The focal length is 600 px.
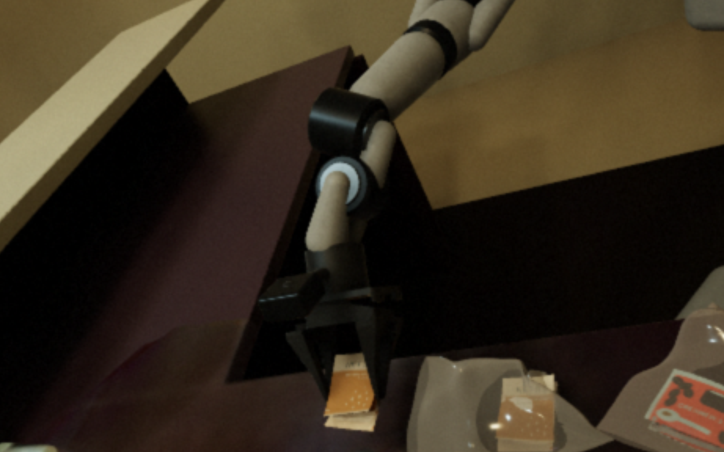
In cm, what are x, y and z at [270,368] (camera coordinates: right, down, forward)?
(-28.0, 43.6, 183.0)

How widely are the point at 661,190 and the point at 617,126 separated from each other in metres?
0.412

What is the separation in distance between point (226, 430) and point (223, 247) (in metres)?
0.398

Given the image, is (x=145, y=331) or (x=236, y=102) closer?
(x=145, y=331)

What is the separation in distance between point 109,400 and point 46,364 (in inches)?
8.68

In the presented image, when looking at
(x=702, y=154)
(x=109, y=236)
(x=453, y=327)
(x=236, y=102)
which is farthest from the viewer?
(x=702, y=154)

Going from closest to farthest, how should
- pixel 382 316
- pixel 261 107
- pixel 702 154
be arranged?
pixel 382 316
pixel 261 107
pixel 702 154

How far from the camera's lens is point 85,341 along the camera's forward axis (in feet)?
3.238

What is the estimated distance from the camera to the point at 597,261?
1.707 m

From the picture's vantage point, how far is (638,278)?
1.603 m

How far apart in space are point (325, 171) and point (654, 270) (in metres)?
1.330

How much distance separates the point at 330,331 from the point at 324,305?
6.4 cm

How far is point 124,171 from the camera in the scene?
4.777ft

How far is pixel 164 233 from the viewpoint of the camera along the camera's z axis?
3.842ft

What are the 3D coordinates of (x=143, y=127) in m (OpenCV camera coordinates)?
(-0.557, -0.249, 1.549)

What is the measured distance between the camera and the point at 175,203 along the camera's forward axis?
1256mm

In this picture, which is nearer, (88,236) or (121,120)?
(88,236)

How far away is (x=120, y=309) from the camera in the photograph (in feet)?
3.338

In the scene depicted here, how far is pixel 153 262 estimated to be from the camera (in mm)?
1097

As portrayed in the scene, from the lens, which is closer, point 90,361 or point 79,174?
point 90,361

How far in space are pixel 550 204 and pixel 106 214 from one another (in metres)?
1.337

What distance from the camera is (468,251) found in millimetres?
1963

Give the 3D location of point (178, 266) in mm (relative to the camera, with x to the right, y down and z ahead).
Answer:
(-321, 70, 1048)
